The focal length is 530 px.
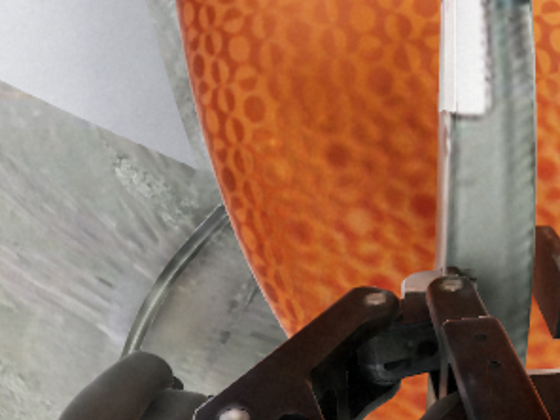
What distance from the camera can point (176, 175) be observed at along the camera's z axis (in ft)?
2.48

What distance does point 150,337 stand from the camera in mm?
788

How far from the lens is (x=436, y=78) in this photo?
223mm

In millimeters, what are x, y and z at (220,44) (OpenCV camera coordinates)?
(-31, -80, 251)

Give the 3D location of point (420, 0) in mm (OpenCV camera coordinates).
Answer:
(62, -96, 222)

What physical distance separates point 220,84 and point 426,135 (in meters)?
0.10

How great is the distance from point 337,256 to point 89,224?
0.64m

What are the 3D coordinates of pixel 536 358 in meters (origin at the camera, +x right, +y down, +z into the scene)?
(0.110, 0.068, 0.208)

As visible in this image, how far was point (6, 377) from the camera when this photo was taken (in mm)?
849

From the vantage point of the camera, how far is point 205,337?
772mm

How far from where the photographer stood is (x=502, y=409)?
0.238 feet

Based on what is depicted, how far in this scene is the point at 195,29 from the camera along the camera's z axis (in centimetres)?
26.1

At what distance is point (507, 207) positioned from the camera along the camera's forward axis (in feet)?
0.42

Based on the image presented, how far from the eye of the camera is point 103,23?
754 millimetres
